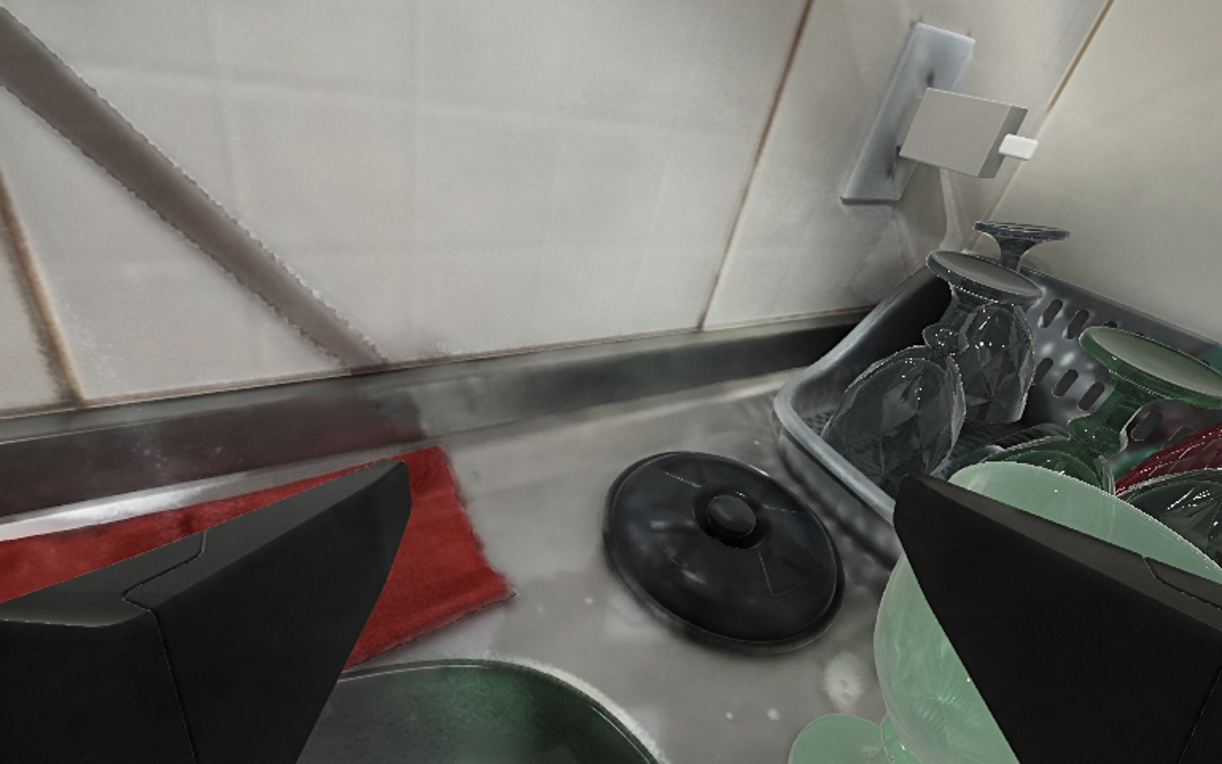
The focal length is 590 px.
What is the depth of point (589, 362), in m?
0.381
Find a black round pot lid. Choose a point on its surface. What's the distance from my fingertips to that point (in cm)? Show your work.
Where the fingertips would meet: pixel (652, 495), depth: about 10.5 cm
Black round pot lid: pixel (723, 559), depth: about 30.9 cm
Forward = object depth - fingertip depth = 30.9 - 10.5 = 20.4 cm
Right of the fingertips: about 5.2 cm
Down from the fingertips: about 7.3 cm
Distance = sqrt(forward^2 + right^2 + down^2) = sqrt(20.4^2 + 5.2^2 + 7.3^2) = 22.3 cm
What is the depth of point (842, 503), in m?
0.373
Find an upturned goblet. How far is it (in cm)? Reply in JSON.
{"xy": [906, 409], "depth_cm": 37.0}
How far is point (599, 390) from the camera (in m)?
0.393
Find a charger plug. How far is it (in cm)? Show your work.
Pixel: (949, 134)
Edge pixels: (904, 123), (1035, 149)
Span in pixels = sqrt((1035 - 904)^2 + (149 - 123)^2) = 134 px
Real span: about 8.4 cm
Distance from the camera = focal length * real span / span in pixels = 590 * 8.4 / 134 = 37.0 cm
